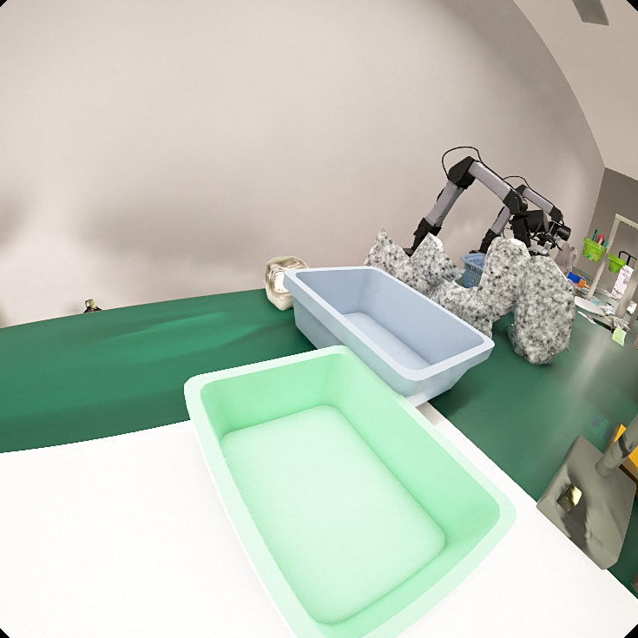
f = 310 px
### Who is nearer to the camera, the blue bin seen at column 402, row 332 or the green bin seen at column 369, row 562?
the green bin

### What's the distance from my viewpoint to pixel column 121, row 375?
about 38.3 centimeters

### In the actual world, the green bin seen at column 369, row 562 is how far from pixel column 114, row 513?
about 25.7 centimeters

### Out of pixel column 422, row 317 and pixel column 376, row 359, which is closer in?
pixel column 376, row 359

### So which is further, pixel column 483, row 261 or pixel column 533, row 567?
pixel column 483, row 261

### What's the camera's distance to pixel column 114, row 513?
about 21.5 centimeters

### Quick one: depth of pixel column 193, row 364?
about 43.9 centimeters

